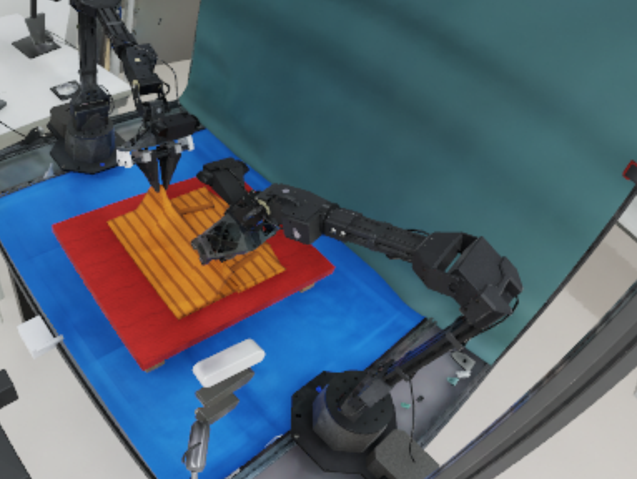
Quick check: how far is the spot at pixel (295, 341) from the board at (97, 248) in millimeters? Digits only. 442
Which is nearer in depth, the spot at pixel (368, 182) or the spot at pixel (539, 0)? spot at pixel (539, 0)
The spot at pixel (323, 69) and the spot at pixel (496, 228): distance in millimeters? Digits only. 534
